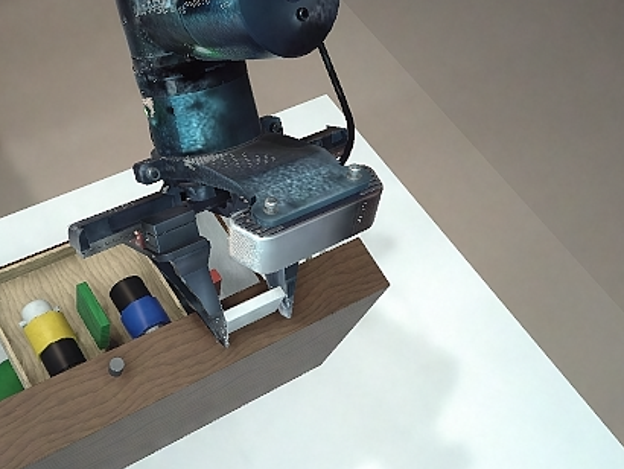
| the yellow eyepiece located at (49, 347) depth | 59 cm |
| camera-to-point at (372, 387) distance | 75 cm |
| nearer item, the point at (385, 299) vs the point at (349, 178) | the point at (349, 178) |
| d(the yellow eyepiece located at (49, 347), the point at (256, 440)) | 19 cm |
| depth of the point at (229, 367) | 49 cm |
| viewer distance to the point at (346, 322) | 56 cm |
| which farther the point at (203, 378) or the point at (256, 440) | the point at (256, 440) |
